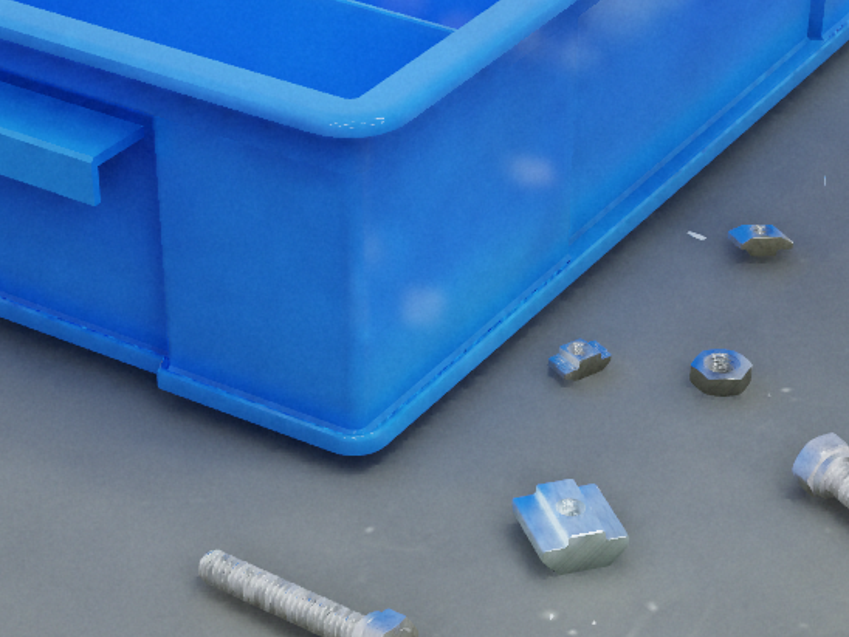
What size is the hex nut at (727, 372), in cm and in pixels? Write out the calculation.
Real size ≈ 1.4 cm
Edge pixels: (689, 372), (751, 372)
Apparent size = 751 − 689 = 62 px
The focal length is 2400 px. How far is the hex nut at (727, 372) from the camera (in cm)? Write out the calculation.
Depth = focal length × real size / apparent size = 2400 × 1.4 / 62 = 54.2 cm
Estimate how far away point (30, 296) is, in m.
0.552
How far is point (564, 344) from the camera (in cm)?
55.0
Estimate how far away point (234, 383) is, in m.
0.525
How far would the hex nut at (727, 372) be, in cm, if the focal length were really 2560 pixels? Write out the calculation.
Depth = focal length × real size / apparent size = 2560 × 1.4 / 62 = 57.8 cm
